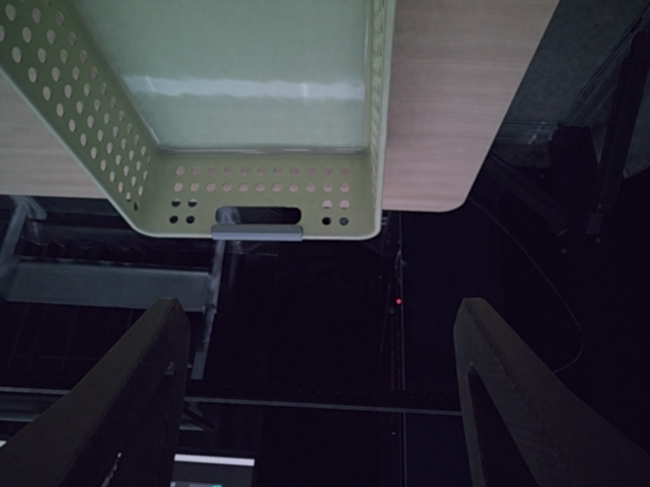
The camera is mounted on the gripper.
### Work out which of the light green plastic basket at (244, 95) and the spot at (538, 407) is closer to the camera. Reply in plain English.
Of the two, the light green plastic basket at (244, 95) and the spot at (538, 407), the one nearest the camera is the spot at (538, 407).

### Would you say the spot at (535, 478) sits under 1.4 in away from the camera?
Nope.

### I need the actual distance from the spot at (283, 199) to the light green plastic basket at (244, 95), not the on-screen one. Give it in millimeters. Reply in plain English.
The light green plastic basket at (244, 95) lies at a distance from the spot at (283, 199) of about 94 mm.

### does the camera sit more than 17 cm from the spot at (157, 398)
Nope.

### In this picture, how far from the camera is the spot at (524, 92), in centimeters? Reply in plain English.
In this image, the depth of the spot at (524, 92) is roughly 122.9 cm.

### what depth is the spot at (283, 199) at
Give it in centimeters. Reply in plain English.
Seen from the camera, the spot at (283, 199) lies at a depth of 43.9 cm.

